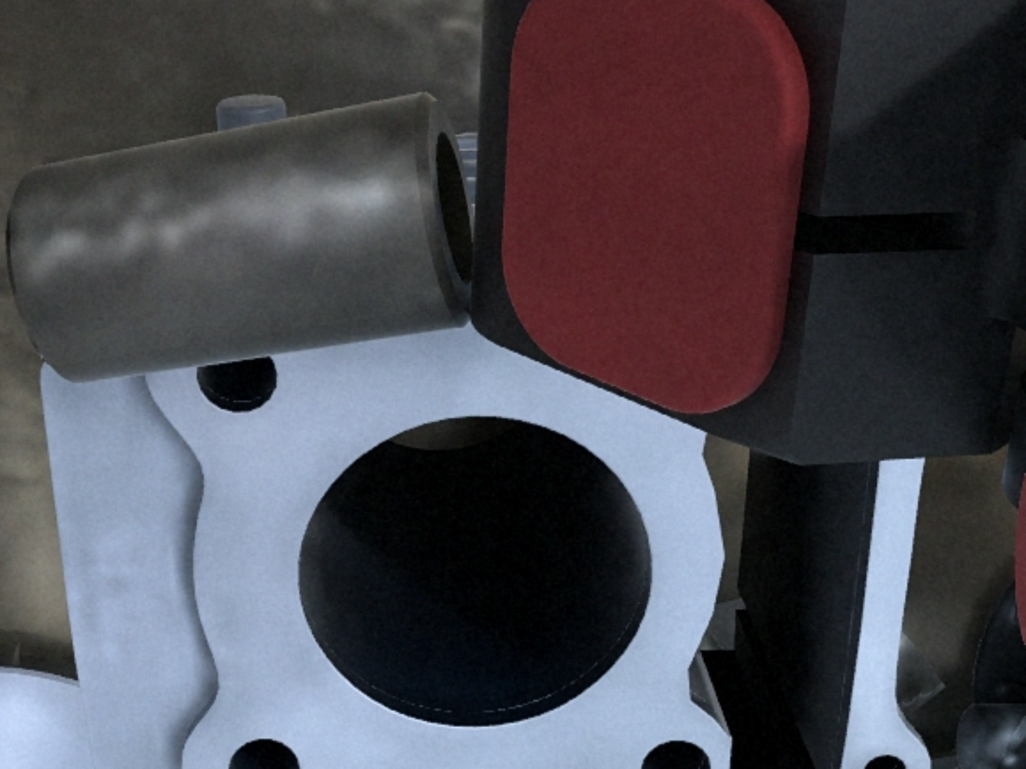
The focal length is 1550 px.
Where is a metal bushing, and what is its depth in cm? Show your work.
Position in the image: (181, 209)
Edge pixels: (12, 292), (470, 204)
Size in the image = sqrt((470 - 12)**2 + (292 - 204)**2) = 466 px
Actual size ~ 4.8 cm
Distance from the camera = focal length * actual size / size in the image = 1550 * 4.8 / 466 = 16.0 cm
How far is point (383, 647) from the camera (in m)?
0.247
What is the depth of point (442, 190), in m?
0.164
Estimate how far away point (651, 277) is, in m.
0.126
